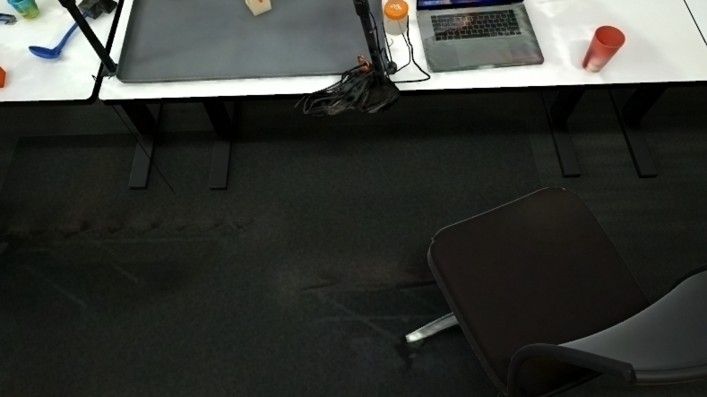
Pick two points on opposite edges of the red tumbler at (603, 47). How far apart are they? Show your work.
Real span ≈ 13.6 cm
Edge pixels: (592, 72), (614, 27)
Span in pixels = √((614 − 592)² + (72 − 27)²) = 50 px
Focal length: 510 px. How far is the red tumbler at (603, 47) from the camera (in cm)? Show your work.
Distance = focal length × real span ÷ span in pixels = 510 × 13.6 ÷ 50 = 138.7 cm
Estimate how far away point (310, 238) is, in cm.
205.3
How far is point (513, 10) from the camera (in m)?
1.622
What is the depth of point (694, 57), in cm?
153.8
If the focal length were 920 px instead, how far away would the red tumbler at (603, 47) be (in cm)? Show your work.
Distance = focal length × real span ÷ span in pixels = 920 × 13.6 ÷ 50 = 250.2 cm
